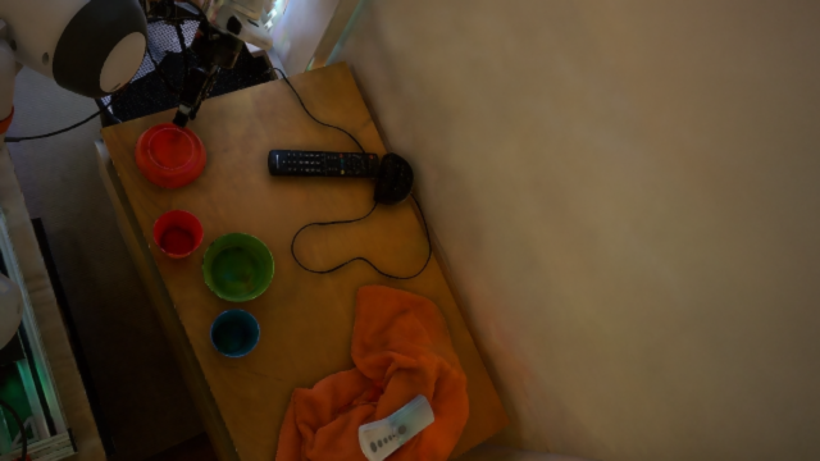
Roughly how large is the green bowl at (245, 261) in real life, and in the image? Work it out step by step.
True size ~ 11.9 cm
Edge pixels: (202, 267), (273, 267)
Apparent size = 273 - 202 = 71 px
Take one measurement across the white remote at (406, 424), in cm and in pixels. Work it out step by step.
True size ~ 13.0 cm
Edge pixels: (361, 448), (431, 411)
Apparent size = sqrt((431 - 361)**2 + (448 - 411)**2) = 79 px
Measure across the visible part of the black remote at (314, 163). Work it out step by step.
True size ~ 21.3 cm
Edge pixels: (267, 163), (379, 165)
Apparent size = sqrt((379 - 267)**2 + (165 - 163)**2) = 112 px
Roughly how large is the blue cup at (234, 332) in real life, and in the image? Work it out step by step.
True size ~ 7.7 cm
Edge pixels: (218, 316), (251, 349)
Apparent size = sqrt((251 - 218)**2 + (349 - 316)**2) = 47 px
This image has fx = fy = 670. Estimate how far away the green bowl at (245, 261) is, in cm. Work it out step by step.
Distance = focal length * true size / apparent size = 670 * 11.9 / 71 = 112.3 cm
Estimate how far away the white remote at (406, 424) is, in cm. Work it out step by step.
Distance = focal length * true size / apparent size = 670 * 13.0 / 79 = 110.3 cm
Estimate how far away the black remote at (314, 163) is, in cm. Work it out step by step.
Distance = focal length * true size / apparent size = 670 * 21.3 / 112 = 127.4 cm
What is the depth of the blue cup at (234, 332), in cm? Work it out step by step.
Distance = focal length * true size / apparent size = 670 * 7.7 / 47 = 109.8 cm
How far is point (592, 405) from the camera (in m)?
1.092
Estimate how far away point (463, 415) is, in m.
1.176
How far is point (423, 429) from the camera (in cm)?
112.9
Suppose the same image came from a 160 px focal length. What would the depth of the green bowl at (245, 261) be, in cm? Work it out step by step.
Distance = focal length * true size / apparent size = 160 * 11.9 / 71 = 26.8 cm
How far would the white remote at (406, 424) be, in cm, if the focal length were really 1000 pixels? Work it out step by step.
Distance = focal length * true size / apparent size = 1000 * 13.0 / 79 = 164.6 cm
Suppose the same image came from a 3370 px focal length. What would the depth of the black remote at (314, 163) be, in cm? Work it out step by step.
Distance = focal length * true size / apparent size = 3370 * 21.3 / 112 = 640.9 cm
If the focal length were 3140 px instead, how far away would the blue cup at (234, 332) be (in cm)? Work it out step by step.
Distance = focal length * true size / apparent size = 3140 * 7.7 / 47 = 514.4 cm
